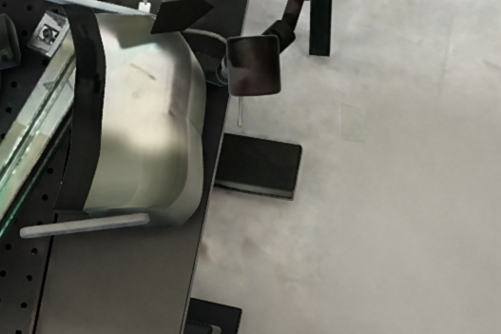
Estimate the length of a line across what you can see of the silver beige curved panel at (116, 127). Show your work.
Real span ≈ 19.2 cm
Opposite edges: (110, 228), (124, 6)
Span in the image = √((124 - 110)² + (228 - 6)²) = 222 px
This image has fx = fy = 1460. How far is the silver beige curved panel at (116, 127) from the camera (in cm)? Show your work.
Depth = focal length · real span / span in the image = 1460 · 19.2 / 222 = 126.3 cm
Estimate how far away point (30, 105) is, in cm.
132.4
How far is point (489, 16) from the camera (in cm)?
212.8
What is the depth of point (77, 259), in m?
1.34
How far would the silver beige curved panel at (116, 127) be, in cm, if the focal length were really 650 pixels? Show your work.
Depth = focal length · real span / span in the image = 650 · 19.2 / 222 = 56.2 cm
